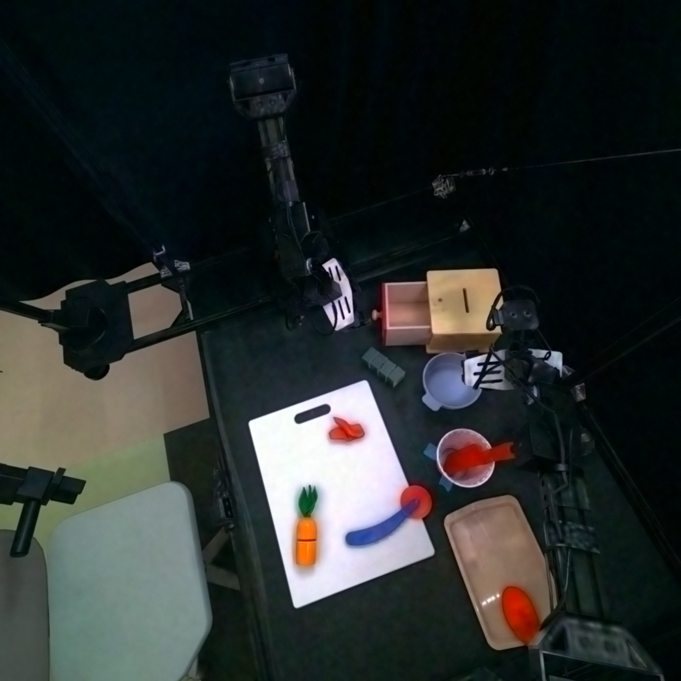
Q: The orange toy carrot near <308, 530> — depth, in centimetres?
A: That's 73.1 cm.
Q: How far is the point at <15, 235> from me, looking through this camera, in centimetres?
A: It's about 85.8 cm away.
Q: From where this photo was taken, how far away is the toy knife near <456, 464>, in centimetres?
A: Depth: 76.4 cm.
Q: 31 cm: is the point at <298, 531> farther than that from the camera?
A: yes
